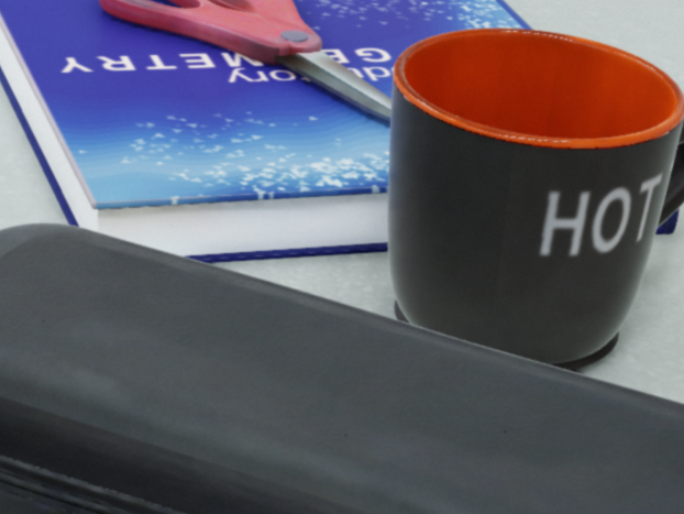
Input: Which has the larger distance to the camera, the spot at pixel (48, 306) or the spot at pixel (230, 215)? Answer in a sentence.
Output: That's the spot at pixel (230, 215).
Input: What's the distance to the red handled scissors at (279, 37) from the camera position, in centimetres? No need to be exact. Tell me briefly.
Output: Roughly 86 cm.
Input: Depth reading at the spot at pixel (153, 331), in centimetres? No need to be exact. Tell me briefly.
Output: Roughly 61 cm from the viewpoint.
Input: what depth is the spot at pixel (89, 374) at
Answer in centimetres. No need to be exact. Tell me briefly.
Output: Roughly 58 cm from the viewpoint.
